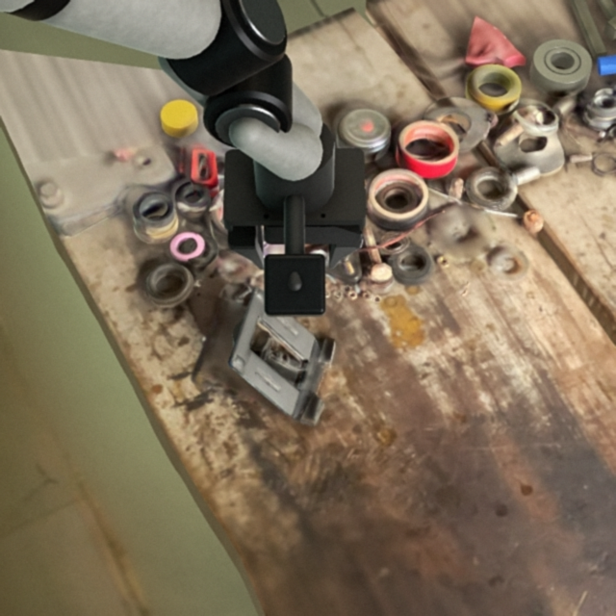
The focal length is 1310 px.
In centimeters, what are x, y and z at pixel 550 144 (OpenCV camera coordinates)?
(20.7, -13.9, 111.5)

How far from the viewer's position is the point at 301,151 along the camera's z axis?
86.7 centimetres

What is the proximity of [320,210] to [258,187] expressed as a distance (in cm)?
4.7

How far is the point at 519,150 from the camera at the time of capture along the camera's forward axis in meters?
1.112

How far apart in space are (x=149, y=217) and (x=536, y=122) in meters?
0.340

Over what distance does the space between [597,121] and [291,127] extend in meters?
0.380

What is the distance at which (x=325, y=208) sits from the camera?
93.0 centimetres

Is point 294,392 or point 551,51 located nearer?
point 294,392

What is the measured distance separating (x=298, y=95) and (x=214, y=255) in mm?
213

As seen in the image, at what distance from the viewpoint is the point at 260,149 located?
84.2 cm

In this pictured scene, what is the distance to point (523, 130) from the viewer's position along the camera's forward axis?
111.3cm

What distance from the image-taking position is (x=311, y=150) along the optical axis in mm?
874

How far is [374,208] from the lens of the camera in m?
1.068

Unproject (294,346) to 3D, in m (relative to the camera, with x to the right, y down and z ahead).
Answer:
(-0.011, 0.030, 0.993)

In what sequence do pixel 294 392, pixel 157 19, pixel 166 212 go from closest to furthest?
1. pixel 157 19
2. pixel 294 392
3. pixel 166 212

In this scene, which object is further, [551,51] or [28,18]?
[551,51]

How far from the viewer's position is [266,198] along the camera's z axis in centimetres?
92.3

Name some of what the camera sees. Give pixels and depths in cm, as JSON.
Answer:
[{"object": "big bearing", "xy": [562, 48], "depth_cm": 116.1}, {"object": "grey bracket", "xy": [265, 343], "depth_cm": 97.6}, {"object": "tin lid", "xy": [359, 129], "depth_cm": 110.6}, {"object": "metal plate", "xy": [526, 162], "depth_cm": 110.6}]
